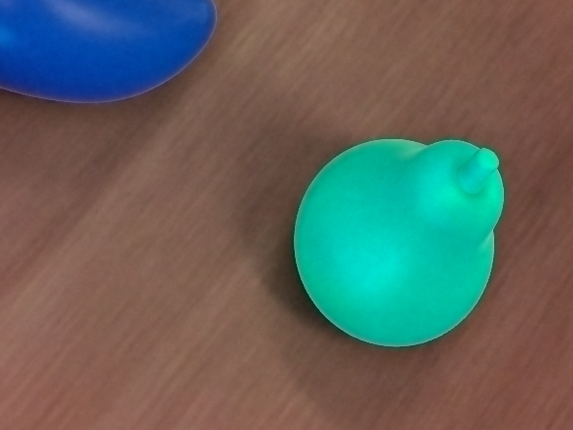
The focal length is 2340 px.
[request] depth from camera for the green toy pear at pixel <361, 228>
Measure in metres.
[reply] 0.452 m
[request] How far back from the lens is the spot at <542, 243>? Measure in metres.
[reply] 0.510 m
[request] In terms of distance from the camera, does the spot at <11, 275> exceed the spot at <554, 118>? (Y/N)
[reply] N
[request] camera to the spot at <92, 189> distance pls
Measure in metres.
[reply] 0.466 m
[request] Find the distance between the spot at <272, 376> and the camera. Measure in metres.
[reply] 0.470 m
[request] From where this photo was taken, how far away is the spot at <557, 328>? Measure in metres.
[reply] 0.505 m
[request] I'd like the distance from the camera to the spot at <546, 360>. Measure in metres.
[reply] 0.501 m
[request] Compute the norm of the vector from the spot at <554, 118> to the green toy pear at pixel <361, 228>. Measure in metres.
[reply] 0.088 m
